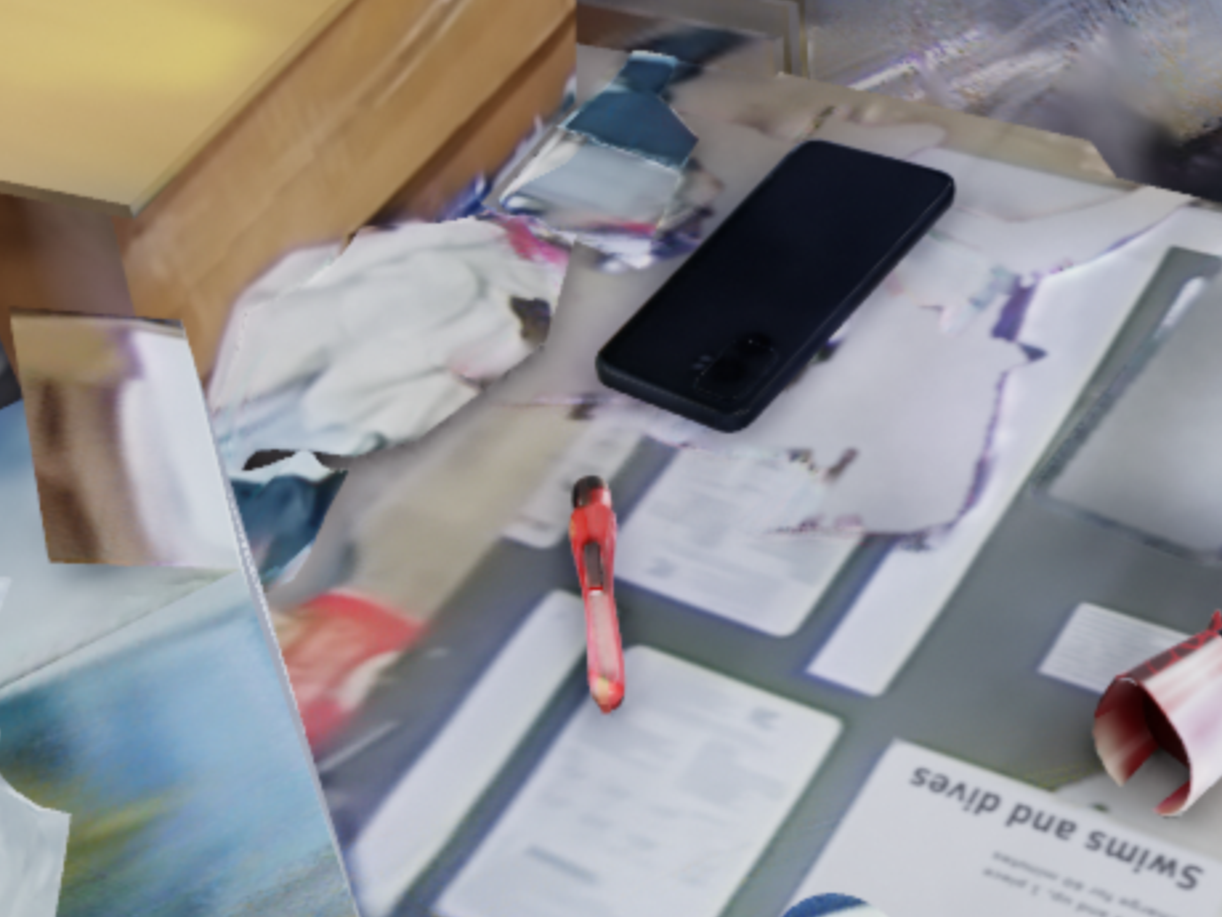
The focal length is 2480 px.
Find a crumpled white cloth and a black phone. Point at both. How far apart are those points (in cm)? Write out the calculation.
Crumpled white cloth: pixel (415, 322), depth ≈ 101.6 cm
Black phone: pixel (808, 283), depth ≈ 101.3 cm
Offset in the image plane ≈ 16.2 cm
Depth offset = 101.6 - 101.3 = 0.3 cm
Distance = √(offset in the image plane² + depth offset²) = √(16.2² + 0.3²) = 16.2 cm
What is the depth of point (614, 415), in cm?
99.6
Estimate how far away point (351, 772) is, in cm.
89.2
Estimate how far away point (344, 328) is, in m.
1.01
